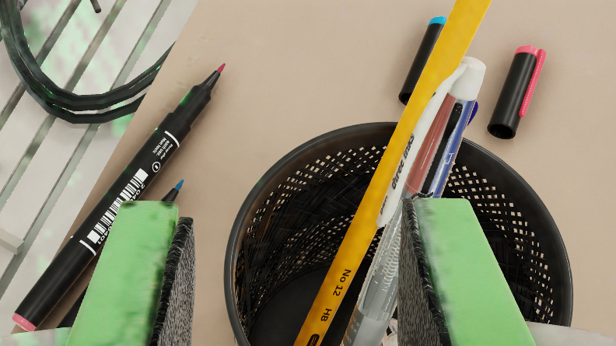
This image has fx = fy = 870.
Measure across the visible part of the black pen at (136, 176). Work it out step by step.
Real size: about 12.4 cm
Opposite edges: (20, 326), (225, 63)
Apparent size = sqrt((225 - 20)^2 + (326 - 63)^2) = 333 px
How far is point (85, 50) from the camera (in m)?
0.52
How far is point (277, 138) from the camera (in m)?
0.33
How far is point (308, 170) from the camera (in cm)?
23.0
